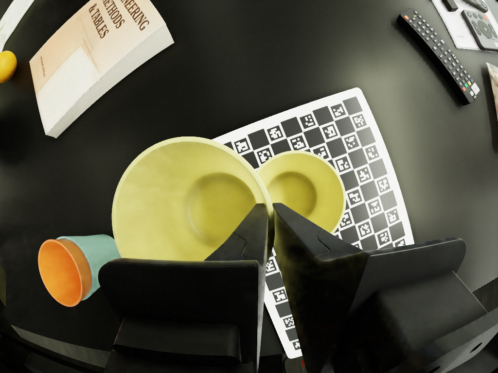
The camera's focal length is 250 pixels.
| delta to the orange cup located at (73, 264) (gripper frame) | 9.4 in to the left; 5.5 in down; 4.1 in forward |
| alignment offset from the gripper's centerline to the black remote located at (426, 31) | 9.8 in to the right; 6.5 in up |
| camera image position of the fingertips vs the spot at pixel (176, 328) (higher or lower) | higher |
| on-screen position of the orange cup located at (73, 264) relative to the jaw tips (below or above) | below |
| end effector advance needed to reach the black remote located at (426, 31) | 7.8 in |
